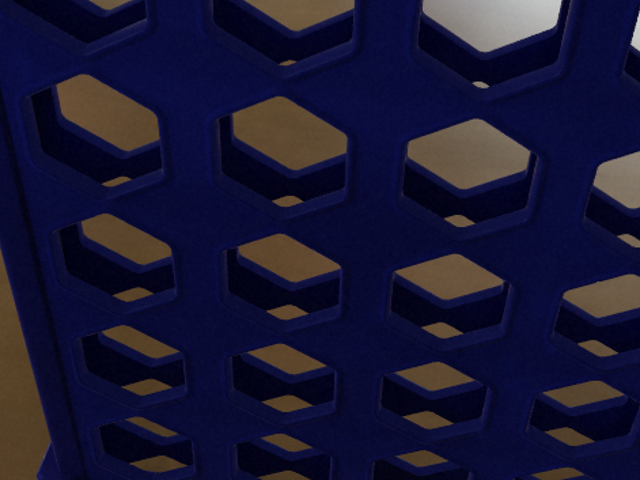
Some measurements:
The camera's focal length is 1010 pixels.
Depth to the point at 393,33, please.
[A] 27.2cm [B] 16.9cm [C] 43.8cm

[B] 16.9cm

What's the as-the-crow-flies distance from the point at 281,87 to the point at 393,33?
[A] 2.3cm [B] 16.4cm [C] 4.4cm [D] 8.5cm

[A] 2.3cm

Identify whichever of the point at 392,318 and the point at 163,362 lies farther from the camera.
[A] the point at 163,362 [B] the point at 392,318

[A] the point at 163,362

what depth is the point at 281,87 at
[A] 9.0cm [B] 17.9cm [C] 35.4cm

[B] 17.9cm

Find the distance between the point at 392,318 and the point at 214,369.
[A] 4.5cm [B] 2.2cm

[A] 4.5cm

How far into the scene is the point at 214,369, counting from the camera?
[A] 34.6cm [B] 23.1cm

[B] 23.1cm

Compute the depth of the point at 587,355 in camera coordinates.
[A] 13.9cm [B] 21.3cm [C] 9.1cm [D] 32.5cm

[B] 21.3cm

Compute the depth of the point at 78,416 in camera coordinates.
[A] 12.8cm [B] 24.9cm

[B] 24.9cm

